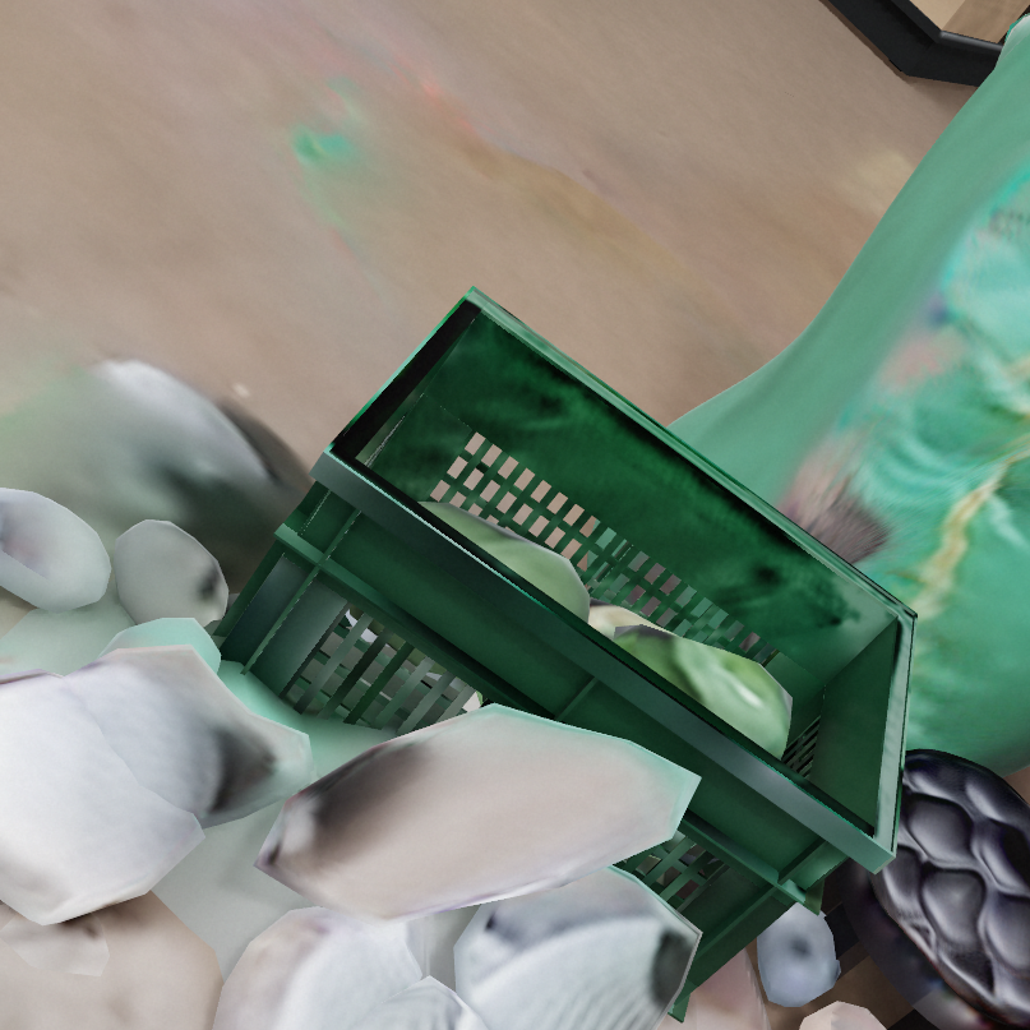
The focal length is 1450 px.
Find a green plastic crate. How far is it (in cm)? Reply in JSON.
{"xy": [789, 592], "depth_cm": 143.3}
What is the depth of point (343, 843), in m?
1.06
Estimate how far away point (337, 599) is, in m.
1.15
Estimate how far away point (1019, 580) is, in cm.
149.4
